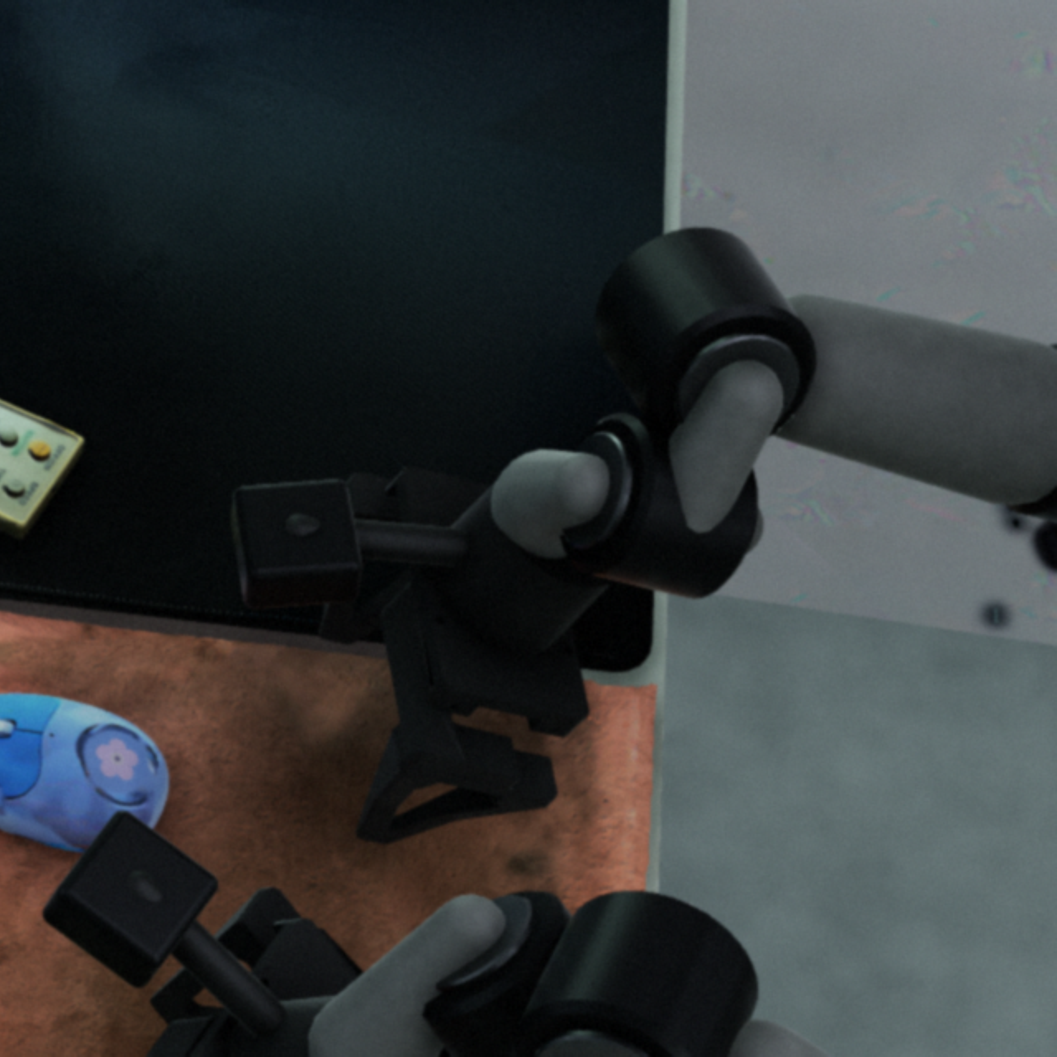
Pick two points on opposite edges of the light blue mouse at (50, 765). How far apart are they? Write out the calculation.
Actual span ~ 5.8 cm
Opposite edges: (30, 840), (69, 700)
Apparent span = sqrt((69 - 30)**2 + (840 - 700)**2) = 145 px
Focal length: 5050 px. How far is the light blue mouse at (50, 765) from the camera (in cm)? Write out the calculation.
Depth = focal length * actual span / apparent span = 5050 * 5.8 / 145 = 202.0 cm
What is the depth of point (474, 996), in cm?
158.6
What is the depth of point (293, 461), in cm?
209.6
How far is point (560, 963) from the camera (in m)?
1.553
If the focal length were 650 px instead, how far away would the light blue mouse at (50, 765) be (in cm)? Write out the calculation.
Depth = focal length * actual span / apparent span = 650 * 5.8 / 145 = 26.0 cm
